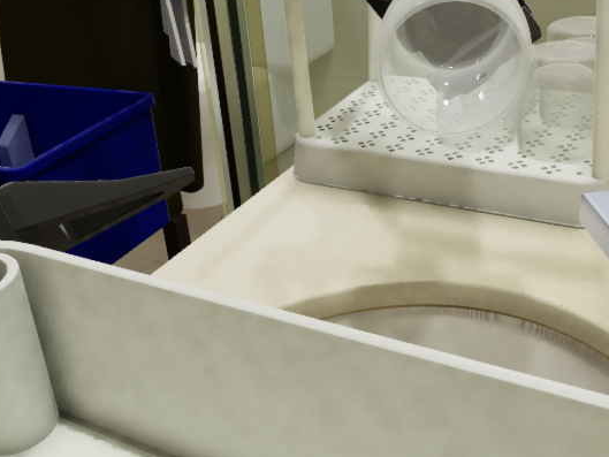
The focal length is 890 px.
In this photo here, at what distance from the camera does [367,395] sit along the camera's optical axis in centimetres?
13.8

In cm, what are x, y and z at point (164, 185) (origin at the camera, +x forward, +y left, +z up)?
(36.5, 5.8, 1.8)

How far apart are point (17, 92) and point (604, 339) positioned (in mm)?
1263

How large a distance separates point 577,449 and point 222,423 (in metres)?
0.064

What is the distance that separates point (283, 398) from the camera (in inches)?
5.85

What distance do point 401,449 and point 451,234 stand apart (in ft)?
1.976

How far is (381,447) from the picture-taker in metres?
0.141

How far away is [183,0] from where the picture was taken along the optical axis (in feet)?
3.692

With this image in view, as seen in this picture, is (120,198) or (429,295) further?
(429,295)

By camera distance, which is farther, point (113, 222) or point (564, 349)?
point (564, 349)

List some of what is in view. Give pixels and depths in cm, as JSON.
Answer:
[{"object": "white drying tray", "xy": [406, 159], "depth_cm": 77.8}, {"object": "clear glass", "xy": [439, 36], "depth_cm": 46.3}]

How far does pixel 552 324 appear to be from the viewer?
0.640 metres

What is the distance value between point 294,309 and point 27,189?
34.9 centimetres

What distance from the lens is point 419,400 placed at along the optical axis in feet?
0.437

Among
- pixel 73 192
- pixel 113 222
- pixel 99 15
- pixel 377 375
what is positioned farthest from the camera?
pixel 99 15

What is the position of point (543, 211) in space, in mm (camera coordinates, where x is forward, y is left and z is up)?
(729, -193, 14)

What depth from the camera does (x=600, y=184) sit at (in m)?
0.707

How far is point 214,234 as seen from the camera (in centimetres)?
76.6
